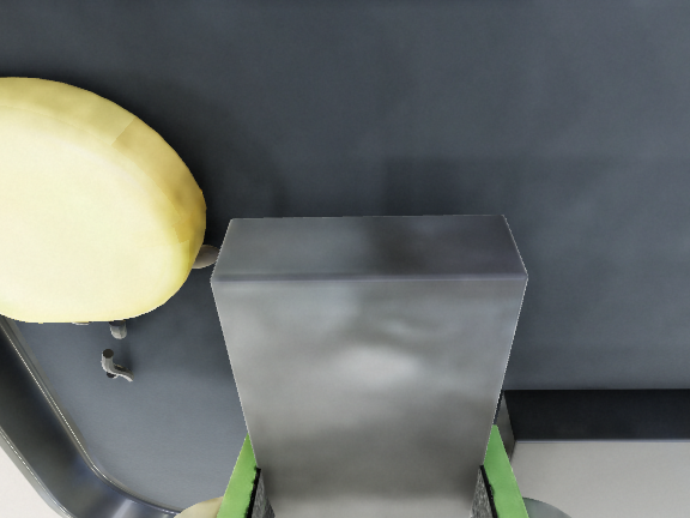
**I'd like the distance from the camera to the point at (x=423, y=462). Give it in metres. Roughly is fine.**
0.13 meters

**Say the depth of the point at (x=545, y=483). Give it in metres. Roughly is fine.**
0.18 meters

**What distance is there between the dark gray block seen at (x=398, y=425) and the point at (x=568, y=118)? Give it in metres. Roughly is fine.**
0.08 meters

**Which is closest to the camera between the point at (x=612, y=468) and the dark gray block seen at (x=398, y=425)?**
The dark gray block seen at (x=398, y=425)

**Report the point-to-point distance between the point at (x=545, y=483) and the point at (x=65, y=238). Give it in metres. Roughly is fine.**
0.17 meters

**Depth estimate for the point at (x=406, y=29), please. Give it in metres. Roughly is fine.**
0.11 meters

